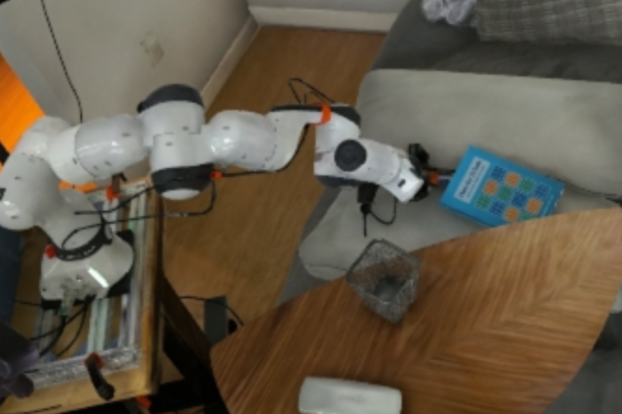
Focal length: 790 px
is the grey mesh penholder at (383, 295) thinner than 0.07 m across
No
